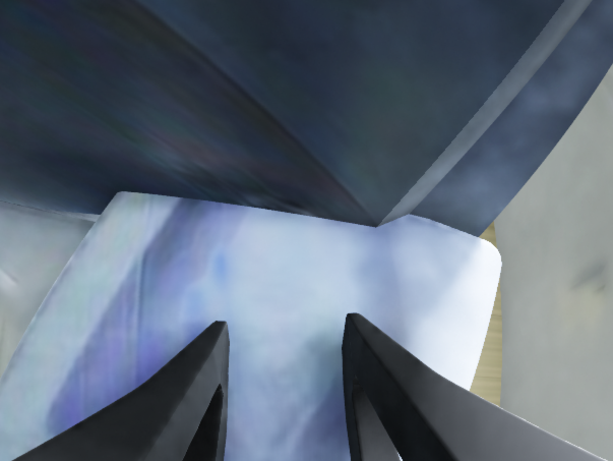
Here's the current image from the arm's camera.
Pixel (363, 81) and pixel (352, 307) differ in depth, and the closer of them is pixel (363, 81).
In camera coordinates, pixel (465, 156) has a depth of 79 mm.
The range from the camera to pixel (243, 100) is 66 mm.
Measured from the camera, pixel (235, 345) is 80 mm away.
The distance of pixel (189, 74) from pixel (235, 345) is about 62 mm.
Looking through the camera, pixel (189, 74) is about 61 mm away.
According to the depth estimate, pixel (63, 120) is 73 mm from the camera.
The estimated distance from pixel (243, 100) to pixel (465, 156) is 54 mm.
